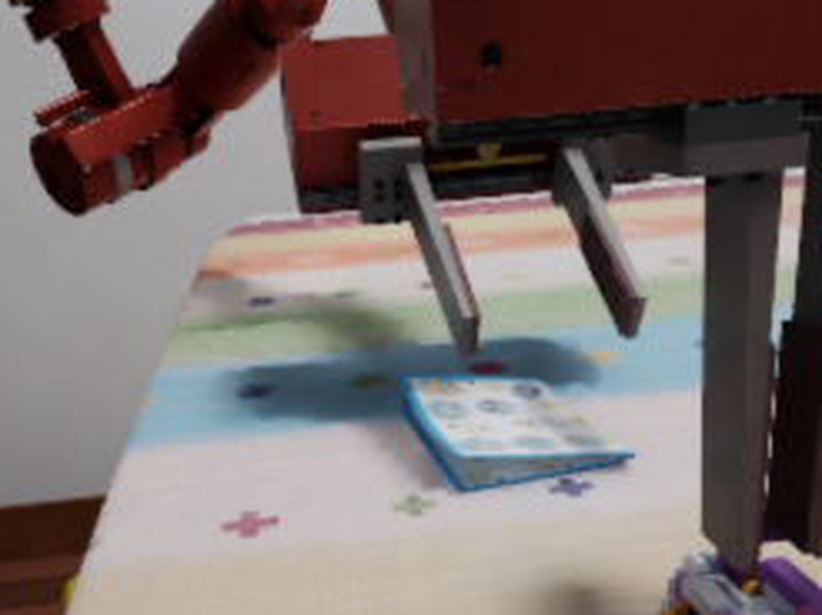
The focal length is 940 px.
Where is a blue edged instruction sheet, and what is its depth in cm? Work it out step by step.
Location: (482, 442)
Opposite edges: (414, 434), (600, 434)
Size in pixels = 600 - 414 = 186 px
True size ≈ 7.9 cm
Depth = focal length · true size / size in pixels = 940 · 7.9 / 186 = 39.9 cm
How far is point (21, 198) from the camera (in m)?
1.677
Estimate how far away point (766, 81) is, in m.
0.171
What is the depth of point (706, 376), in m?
0.224
